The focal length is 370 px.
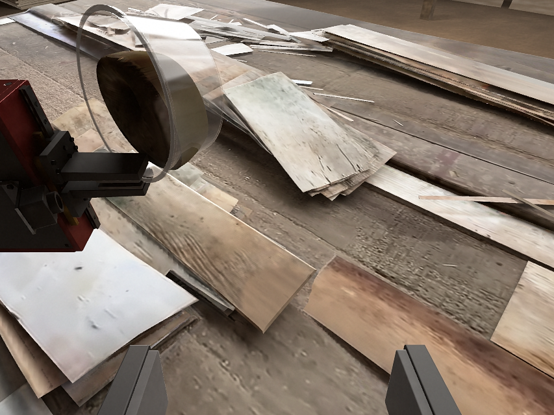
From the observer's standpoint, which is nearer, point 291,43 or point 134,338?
point 134,338

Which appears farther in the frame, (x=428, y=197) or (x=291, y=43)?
(x=291, y=43)

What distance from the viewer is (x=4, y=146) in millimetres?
260

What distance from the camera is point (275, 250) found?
481mm

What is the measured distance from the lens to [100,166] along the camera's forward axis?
0.291 meters

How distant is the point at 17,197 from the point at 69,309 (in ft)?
0.703

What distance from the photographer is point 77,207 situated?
31.0 cm

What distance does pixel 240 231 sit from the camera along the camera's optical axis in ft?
1.660

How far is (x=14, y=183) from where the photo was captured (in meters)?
0.274

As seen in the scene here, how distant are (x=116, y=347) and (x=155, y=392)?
12.46 inches

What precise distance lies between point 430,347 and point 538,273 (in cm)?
19.7

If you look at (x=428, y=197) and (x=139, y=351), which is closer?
(x=139, y=351)

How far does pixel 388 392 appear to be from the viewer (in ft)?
0.421

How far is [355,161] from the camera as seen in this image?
0.635 meters

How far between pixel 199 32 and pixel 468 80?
0.875m

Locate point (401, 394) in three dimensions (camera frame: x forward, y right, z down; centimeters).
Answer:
(11.7, 3.9, 5.9)

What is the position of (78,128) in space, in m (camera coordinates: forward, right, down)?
(0.759, -0.414, -0.165)
